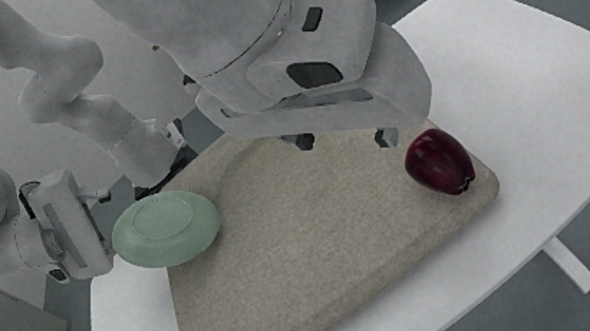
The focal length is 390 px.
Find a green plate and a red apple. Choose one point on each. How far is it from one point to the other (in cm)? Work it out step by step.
Green plate: pixel (161, 218), depth: about 59.2 cm
Red apple: pixel (444, 165), depth: about 37.9 cm
Gap in the image plane: about 36.5 cm
Depth gap = 59.2 - 37.9 = 21.3 cm
Straight-line distance = sqrt(gap in the image plane^2 + depth gap^2) = sqrt(36.5^2 + 21.3^2) = 42.3 cm
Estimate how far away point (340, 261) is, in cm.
45.3
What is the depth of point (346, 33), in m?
0.205
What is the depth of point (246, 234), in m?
0.566
